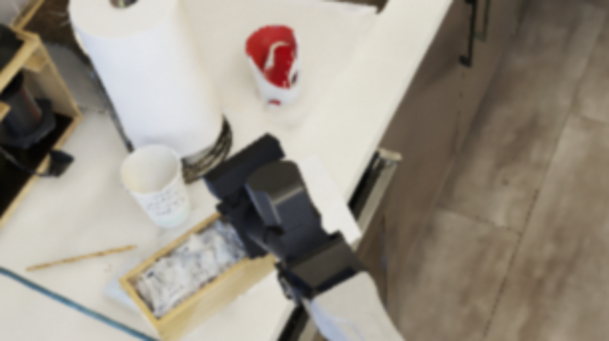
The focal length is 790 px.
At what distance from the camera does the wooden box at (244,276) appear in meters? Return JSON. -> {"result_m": 1.01}
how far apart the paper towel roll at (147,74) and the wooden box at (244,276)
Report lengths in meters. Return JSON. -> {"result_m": 0.30}
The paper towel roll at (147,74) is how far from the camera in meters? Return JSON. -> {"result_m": 1.07}
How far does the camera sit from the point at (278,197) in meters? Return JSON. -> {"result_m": 0.80}
